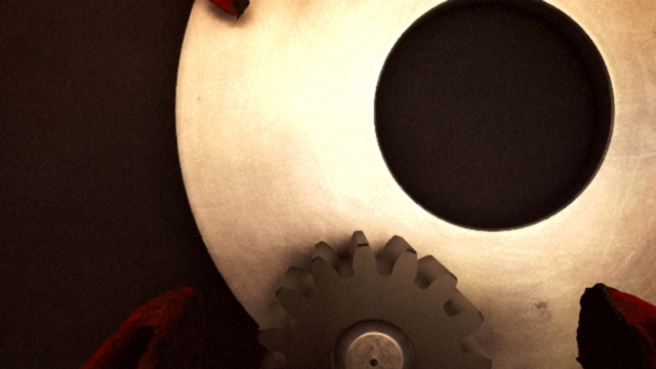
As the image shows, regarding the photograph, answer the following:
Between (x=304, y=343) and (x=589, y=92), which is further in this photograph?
(x=589, y=92)

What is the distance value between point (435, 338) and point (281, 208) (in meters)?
0.044

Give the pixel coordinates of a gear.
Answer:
(320, 304)

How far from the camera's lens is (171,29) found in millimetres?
149

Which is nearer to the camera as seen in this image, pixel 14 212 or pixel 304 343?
pixel 304 343

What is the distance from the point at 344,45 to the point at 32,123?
0.242 feet

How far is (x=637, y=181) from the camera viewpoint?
14.0 cm

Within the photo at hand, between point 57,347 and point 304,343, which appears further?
point 57,347

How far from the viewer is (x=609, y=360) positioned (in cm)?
8.8

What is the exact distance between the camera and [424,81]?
14.8cm

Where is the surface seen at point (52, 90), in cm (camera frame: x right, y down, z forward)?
(-6.3, -2.1, 14.9)

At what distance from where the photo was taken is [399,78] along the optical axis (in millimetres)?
148

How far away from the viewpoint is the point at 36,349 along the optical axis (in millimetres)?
151

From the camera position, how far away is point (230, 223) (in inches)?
5.56

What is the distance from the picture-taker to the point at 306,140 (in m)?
0.141

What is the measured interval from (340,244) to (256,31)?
0.162ft

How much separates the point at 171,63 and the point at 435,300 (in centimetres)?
8.0

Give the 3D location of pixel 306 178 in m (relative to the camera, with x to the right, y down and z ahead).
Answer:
(-0.005, -0.001, 0.141)
